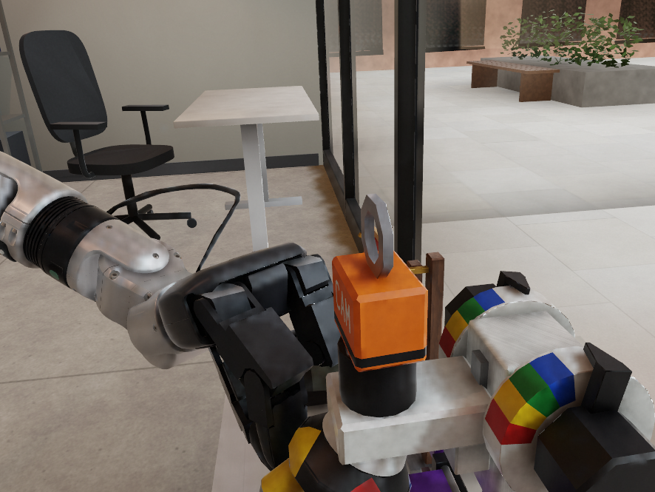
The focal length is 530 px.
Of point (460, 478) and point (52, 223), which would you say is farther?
point (52, 223)

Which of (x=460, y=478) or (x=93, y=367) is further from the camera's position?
(x=93, y=367)

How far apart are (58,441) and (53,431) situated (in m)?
0.054

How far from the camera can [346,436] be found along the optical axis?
8.24 inches

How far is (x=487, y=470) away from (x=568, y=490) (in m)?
0.060

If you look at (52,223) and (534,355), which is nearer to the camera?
(534,355)

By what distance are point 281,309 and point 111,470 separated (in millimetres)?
1392

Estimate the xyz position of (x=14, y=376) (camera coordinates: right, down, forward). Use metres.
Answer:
(-1.073, 0.448, 1.866)

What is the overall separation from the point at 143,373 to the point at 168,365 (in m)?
1.626

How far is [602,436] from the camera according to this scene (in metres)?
0.182

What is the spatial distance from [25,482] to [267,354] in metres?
1.518

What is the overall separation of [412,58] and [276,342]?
145.1 centimetres

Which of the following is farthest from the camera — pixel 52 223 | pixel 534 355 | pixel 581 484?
pixel 52 223

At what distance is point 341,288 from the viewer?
0.207 meters

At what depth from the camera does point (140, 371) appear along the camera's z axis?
73.11 inches

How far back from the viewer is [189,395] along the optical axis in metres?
1.725

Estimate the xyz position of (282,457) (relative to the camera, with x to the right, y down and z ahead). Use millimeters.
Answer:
(-21, 100, 255)

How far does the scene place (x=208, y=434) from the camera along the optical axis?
1556mm

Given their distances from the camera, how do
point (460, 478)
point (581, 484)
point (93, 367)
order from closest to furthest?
point (581, 484)
point (460, 478)
point (93, 367)

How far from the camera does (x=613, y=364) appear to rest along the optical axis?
19.0 centimetres

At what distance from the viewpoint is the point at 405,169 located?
1.672 m

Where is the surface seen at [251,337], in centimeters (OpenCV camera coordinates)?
(-3.5, 4.2, 24.7)

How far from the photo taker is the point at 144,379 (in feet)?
5.960
